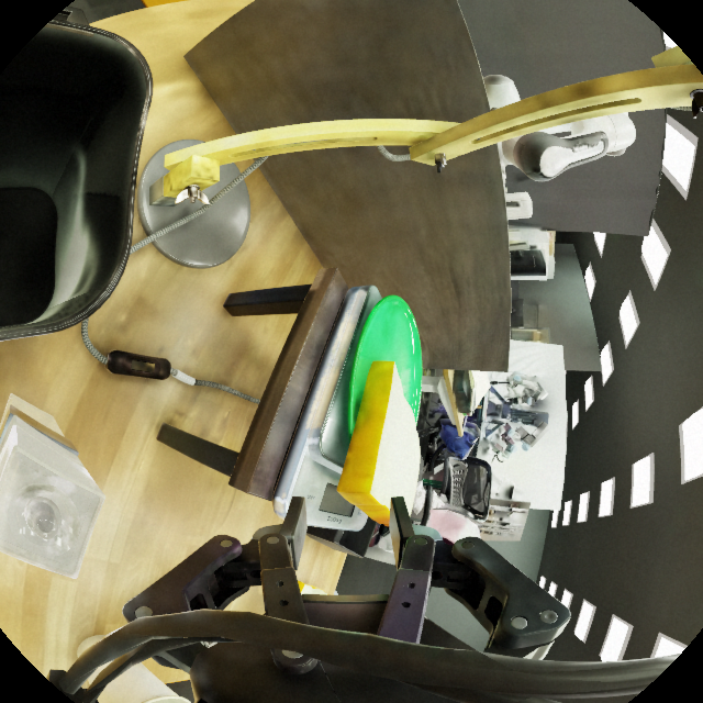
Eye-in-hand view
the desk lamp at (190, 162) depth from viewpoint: 18.1 cm
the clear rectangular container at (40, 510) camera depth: 6.0 cm
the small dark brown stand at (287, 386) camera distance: 20.5 cm
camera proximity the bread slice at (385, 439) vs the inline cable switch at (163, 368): the bread slice
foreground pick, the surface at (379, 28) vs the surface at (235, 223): the surface at (379, 28)
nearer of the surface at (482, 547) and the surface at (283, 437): the surface at (482, 547)
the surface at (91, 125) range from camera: 8.8 cm
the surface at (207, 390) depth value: 30.4 cm
